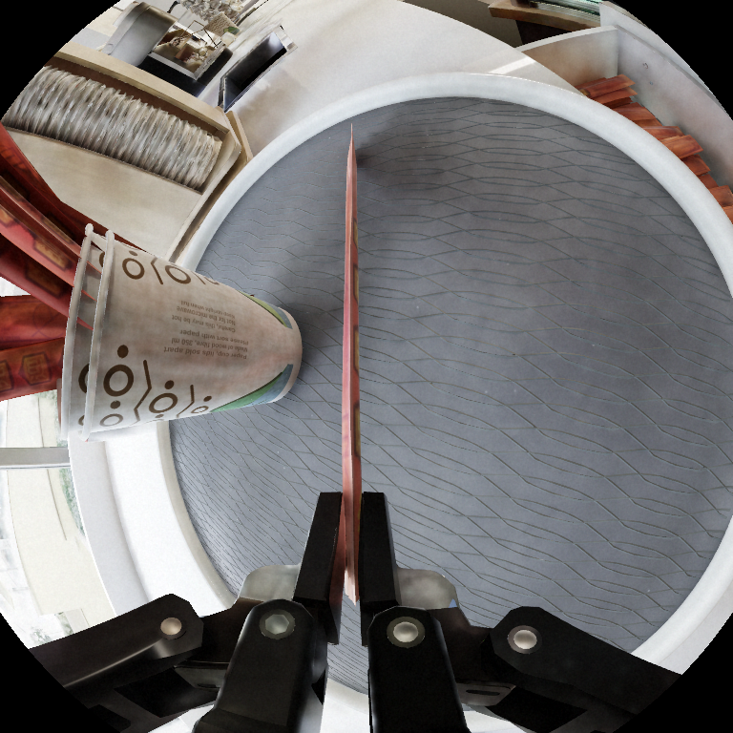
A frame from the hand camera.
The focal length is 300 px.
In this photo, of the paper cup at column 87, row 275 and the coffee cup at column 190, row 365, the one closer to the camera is the paper cup.
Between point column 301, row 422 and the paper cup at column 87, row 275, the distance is 129 mm.
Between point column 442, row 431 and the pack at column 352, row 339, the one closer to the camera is the pack at column 352, row 339.
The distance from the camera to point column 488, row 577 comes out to 106 mm.
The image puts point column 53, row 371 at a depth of 93 mm.
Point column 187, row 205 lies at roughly 252 mm from the camera.
